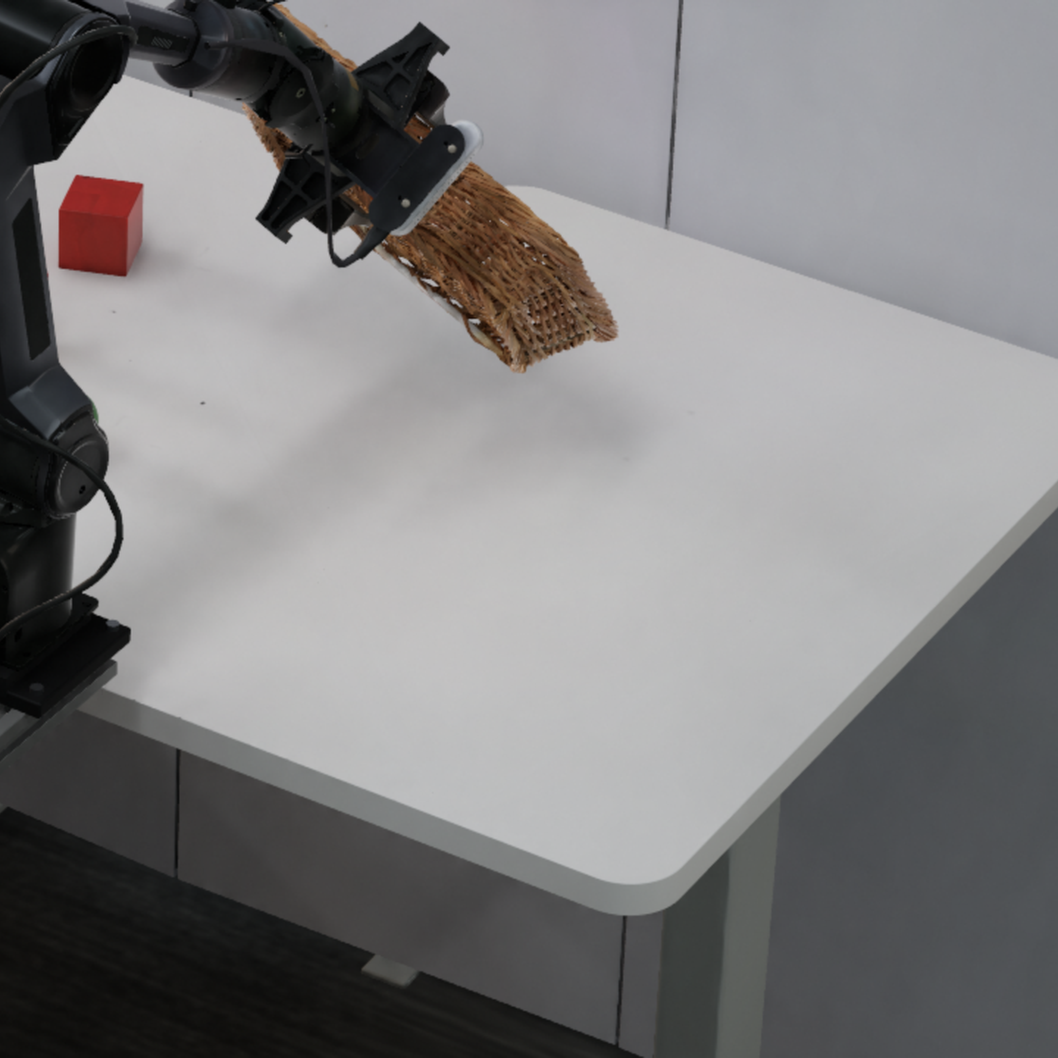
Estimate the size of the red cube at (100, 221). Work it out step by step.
Real size ≈ 6.7 cm
Edge pixels: (94, 273), (106, 179)
Size in the image = √((106 - 94)² + (273 - 179)²) = 95 px
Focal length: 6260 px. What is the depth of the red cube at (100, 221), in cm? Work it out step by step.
Depth = focal length · real size / size in the image = 6260 · 6.7 / 95 = 441.5 cm
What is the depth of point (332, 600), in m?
4.06
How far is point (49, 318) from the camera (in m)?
3.77
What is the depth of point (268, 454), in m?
4.20
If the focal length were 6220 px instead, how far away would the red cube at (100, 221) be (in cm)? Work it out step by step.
Depth = focal length · real size / size in the image = 6220 · 6.7 / 95 = 438.7 cm
